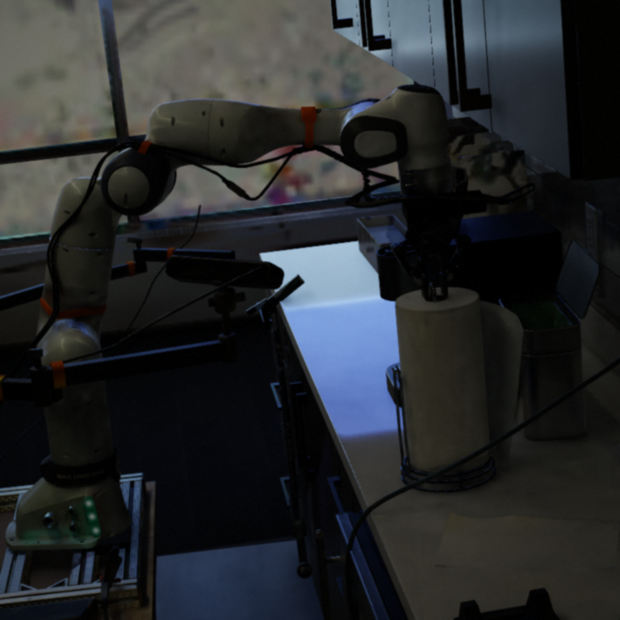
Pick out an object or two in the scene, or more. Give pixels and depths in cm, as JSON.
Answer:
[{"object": "white paper sheet", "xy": [601, 545], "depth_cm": 238.9}, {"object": "wire paper towel holder", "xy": [405, 460], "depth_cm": 272.3}]

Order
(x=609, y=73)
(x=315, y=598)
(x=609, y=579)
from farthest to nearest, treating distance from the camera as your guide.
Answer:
(x=315, y=598)
(x=609, y=579)
(x=609, y=73)

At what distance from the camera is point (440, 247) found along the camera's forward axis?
2.59 metres

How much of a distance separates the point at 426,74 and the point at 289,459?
105.7 centimetres

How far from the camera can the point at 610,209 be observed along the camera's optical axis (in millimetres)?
3093

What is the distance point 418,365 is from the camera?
260.8 cm

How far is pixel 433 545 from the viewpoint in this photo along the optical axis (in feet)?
8.04

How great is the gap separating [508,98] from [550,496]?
2.222 ft

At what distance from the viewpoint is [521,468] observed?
8.916ft

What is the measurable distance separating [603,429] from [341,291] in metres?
1.23

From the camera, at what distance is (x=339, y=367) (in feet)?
11.05

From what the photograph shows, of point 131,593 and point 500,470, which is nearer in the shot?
point 131,593

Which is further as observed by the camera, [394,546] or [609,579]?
[394,546]

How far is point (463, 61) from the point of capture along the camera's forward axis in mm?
2446

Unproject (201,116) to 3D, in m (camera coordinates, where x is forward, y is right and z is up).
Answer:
(2.525, -0.177, 0.316)

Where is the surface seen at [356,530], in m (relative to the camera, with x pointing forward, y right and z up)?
(2.575, 0.077, -0.368)

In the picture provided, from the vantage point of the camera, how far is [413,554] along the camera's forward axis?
2.43 meters

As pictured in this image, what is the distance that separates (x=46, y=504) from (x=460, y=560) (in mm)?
759
